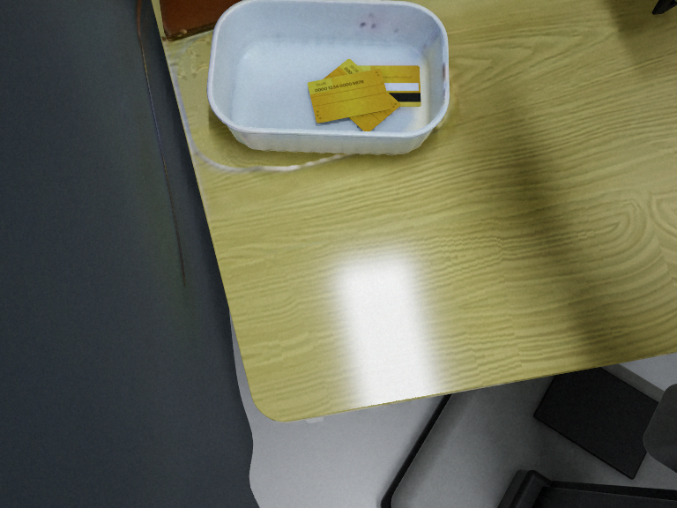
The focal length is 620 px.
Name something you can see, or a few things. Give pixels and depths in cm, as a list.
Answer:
- yellow credit card [334, 98]: 71.0 cm
- white storage box [271, 76]: 72.8 cm

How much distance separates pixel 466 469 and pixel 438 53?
75.2 centimetres

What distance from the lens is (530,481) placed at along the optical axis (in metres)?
1.028

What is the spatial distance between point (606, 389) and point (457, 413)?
278mm

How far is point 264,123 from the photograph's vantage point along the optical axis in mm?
708

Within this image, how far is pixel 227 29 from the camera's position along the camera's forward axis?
2.269 feet

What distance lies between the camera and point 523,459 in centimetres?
112.0

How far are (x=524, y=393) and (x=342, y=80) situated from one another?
719mm

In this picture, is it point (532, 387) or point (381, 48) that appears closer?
point (381, 48)

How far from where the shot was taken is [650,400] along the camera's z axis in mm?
1144

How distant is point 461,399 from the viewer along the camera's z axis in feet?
3.814

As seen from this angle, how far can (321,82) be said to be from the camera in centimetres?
71.7

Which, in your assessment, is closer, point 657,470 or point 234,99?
point 234,99

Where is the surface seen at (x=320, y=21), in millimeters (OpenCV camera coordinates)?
(-21, -264, 710)

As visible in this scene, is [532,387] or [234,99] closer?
[234,99]

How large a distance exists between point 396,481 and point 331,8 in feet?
2.885

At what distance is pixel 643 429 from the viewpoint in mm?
1128

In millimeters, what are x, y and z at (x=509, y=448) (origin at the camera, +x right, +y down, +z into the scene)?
(307, 350, 1125)
